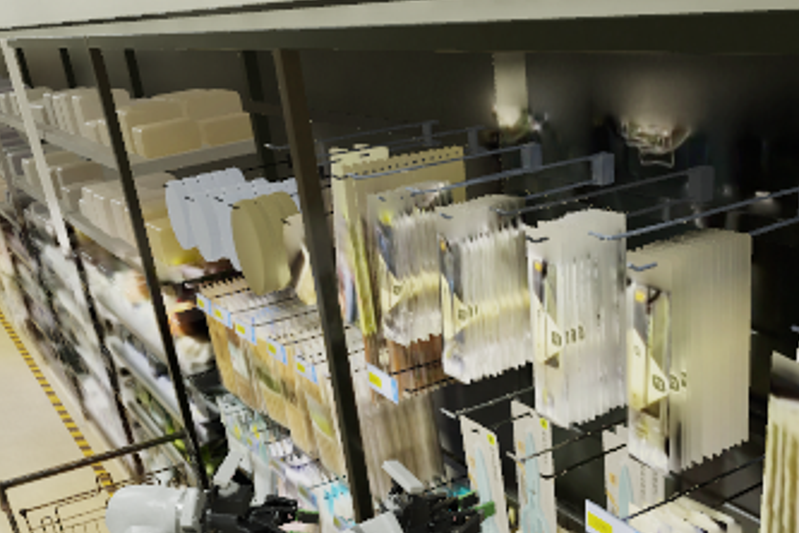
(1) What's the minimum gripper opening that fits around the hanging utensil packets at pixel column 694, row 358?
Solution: 5.8 in
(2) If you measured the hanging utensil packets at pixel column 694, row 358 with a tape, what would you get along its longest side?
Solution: 10.9 in
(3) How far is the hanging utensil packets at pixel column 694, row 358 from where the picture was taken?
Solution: 41.5 in
